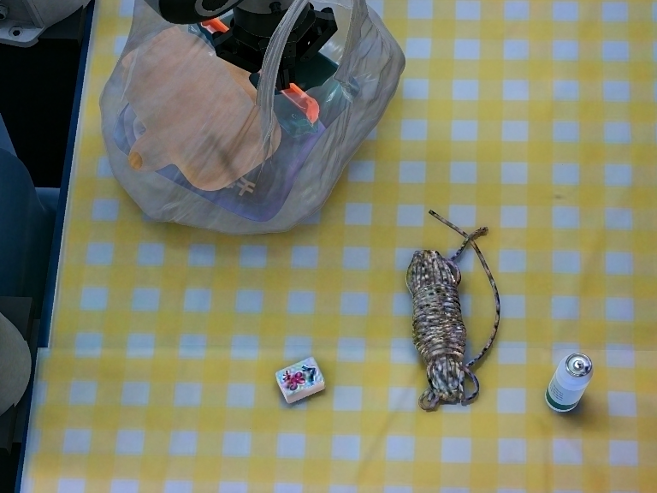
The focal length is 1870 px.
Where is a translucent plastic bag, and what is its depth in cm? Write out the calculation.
Location: (263, 183)
Endpoints: (100, 117), (381, 117)
Size in pixels = 381 - 100 = 281 px
Actual size ≈ 30.0 cm
Distance = focal length × actual size / size in pixels = 1870 × 30.0 / 281 = 199.6 cm
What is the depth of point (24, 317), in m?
1.95
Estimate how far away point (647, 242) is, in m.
1.96
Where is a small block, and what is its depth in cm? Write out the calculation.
Location: (292, 380)
Endpoints: (280, 389), (320, 371)
Size in pixels = √((320 - 280)² + (389 - 371)²) = 44 px
Actual size ≈ 4.4 cm
Distance = focal length × actual size / size in pixels = 1870 × 4.4 / 44 = 187.0 cm
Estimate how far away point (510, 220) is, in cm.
198.7
